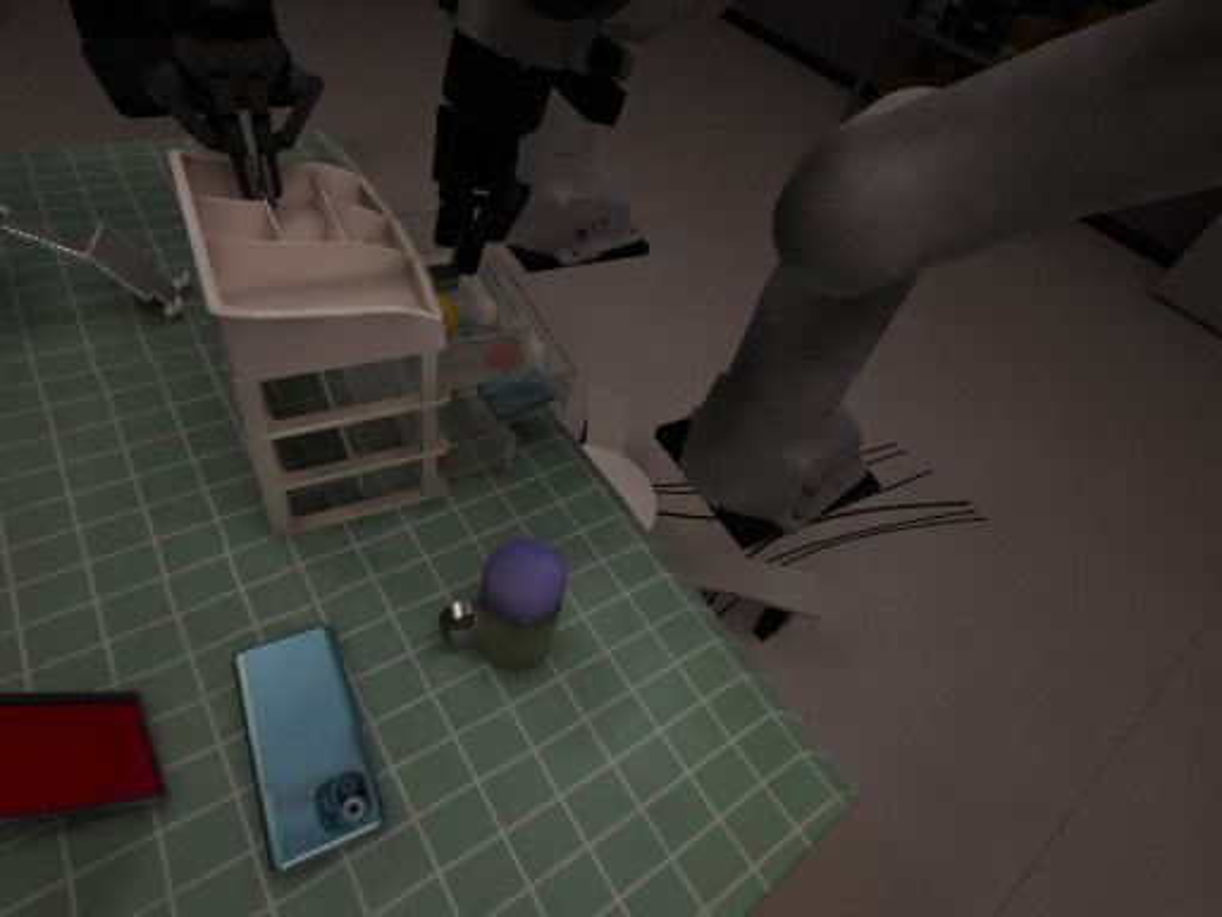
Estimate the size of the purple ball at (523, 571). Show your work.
True size ≈ 6.2 cm
Edges: (523, 537), (523, 623)
Apparent size = 623 - 537 = 86 px
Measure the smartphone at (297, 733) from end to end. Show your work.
True size ≈ 16.2 cm
Edges: (271, 640), (331, 852)
Apparent size = sqrt((331 - 271)^2 + (852 - 640)^2) = 220 px
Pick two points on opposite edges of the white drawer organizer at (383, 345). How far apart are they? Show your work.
True size ≈ 30.5 cm
Edges: (343, 169), (437, 496)
Apparent size = sqrt((437 - 343)^2 + (496 - 169)^2) = 340 px
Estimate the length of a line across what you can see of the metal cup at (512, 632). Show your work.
True size ≈ 9.8 cm
Edges: (436, 619), (555, 640)
Apparent size = sqrt((555 - 436)^2 + (640 - 619)^2) = 121 px
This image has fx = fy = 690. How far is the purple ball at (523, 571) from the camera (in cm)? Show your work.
Depth = focal length * true size / apparent size = 690 * 6.2 / 86 = 49.7 cm
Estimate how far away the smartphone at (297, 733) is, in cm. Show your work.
Depth = focal length * true size / apparent size = 690 * 16.2 / 220 = 50.8 cm
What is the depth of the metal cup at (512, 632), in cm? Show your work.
Depth = focal length * true size / apparent size = 690 * 9.8 / 121 = 55.9 cm
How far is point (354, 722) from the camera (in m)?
0.505
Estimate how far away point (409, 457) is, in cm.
60.5
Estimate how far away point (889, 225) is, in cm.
42.5
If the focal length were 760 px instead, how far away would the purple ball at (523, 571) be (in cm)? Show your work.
Depth = focal length * true size / apparent size = 760 * 6.2 / 86 = 54.8 cm
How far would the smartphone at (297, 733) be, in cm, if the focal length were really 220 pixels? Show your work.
Depth = focal length * true size / apparent size = 220 * 16.2 / 220 = 16.2 cm
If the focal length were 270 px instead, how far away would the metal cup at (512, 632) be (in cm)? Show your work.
Depth = focal length * true size / apparent size = 270 * 9.8 / 121 = 21.9 cm
